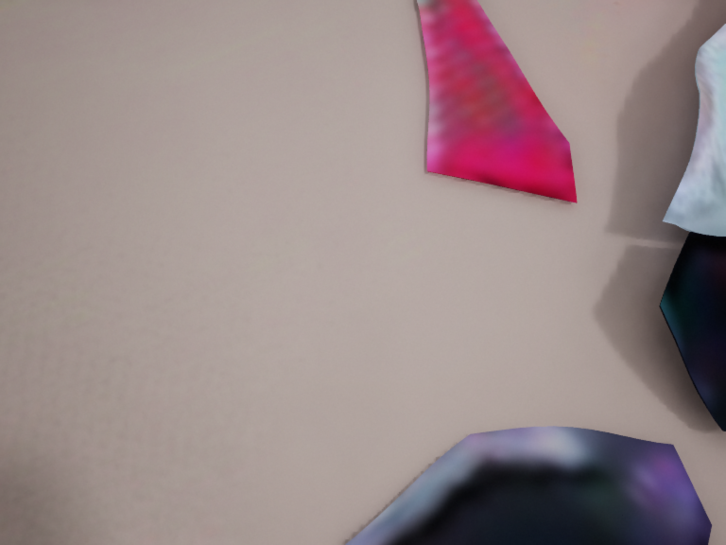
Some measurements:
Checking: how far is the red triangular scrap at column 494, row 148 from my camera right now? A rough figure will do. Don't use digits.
Twenty-eight centimetres
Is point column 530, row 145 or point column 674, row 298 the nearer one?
Point column 674, row 298
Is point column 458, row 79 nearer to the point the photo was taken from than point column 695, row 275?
No
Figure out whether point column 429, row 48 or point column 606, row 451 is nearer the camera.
Point column 606, row 451
